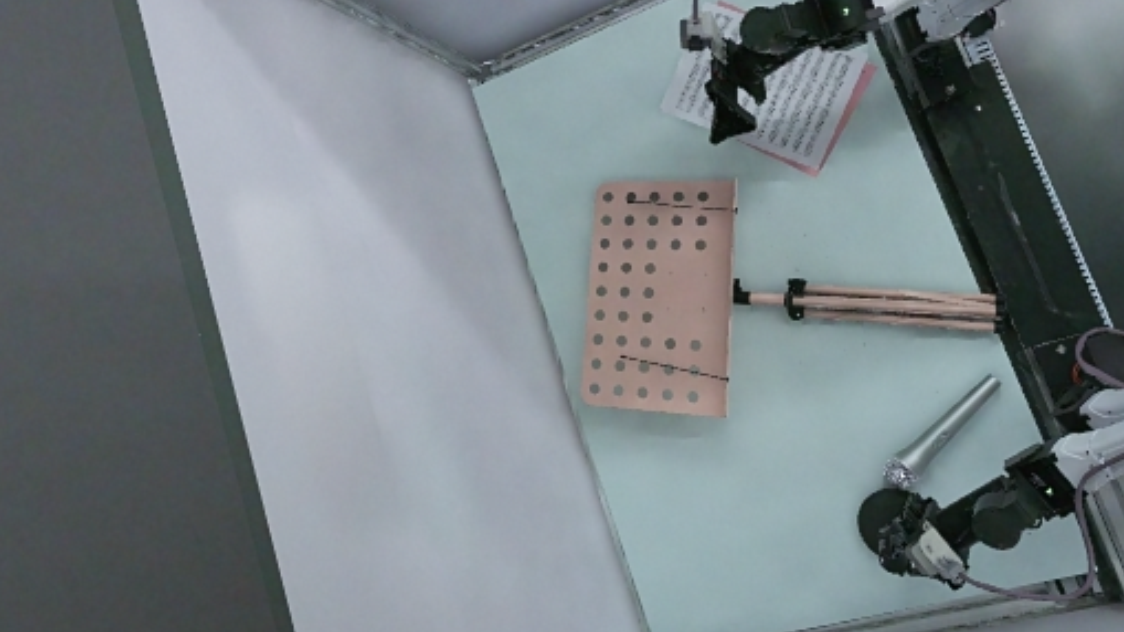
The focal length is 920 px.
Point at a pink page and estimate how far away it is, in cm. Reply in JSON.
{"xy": [855, 93], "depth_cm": 156.3}
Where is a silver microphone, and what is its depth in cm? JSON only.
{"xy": [915, 456], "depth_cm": 145.8}
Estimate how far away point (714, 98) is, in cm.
128.6
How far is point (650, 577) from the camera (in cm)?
164.4
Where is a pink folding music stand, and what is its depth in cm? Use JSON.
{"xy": [709, 281], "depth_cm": 157.8}
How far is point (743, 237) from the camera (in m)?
1.619
